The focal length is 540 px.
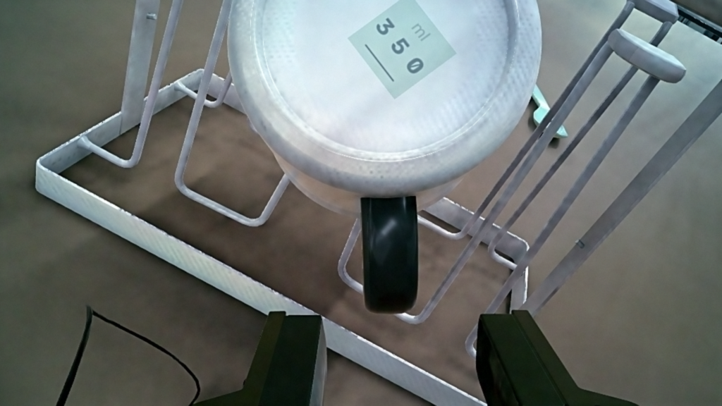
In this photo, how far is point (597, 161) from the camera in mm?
182

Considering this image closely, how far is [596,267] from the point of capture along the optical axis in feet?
1.198

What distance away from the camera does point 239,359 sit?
0.211 meters

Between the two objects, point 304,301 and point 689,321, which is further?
point 689,321

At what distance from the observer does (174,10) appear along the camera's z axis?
0.204 metres

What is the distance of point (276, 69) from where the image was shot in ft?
0.476

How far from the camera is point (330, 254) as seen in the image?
0.902 feet

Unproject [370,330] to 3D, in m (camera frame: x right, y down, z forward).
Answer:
(0.004, 0.058, 0.247)

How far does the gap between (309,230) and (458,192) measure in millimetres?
129

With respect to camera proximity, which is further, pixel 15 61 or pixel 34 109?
pixel 15 61

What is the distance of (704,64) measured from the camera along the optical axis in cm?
116.4

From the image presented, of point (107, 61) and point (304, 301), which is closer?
point (304, 301)

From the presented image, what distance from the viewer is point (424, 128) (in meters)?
0.144

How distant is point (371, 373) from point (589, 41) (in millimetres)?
830

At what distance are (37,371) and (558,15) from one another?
38.44 inches

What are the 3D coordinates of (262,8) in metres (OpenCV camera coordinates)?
(-0.026, -0.052, 0.146)

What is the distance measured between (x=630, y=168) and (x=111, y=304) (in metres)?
0.489
